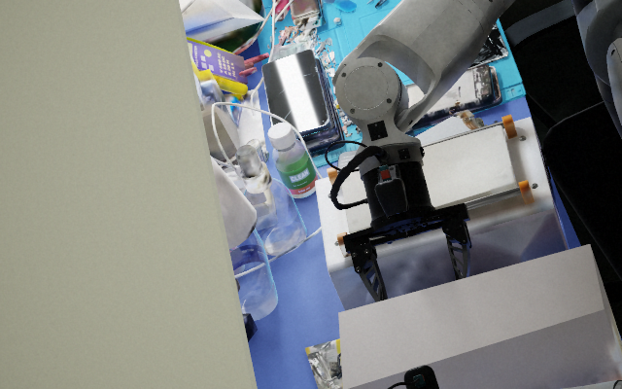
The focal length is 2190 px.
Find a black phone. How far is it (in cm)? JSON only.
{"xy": [290, 88], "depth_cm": 304.1}
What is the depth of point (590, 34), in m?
2.101
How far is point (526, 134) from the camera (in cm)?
272.3
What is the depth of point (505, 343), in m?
2.342
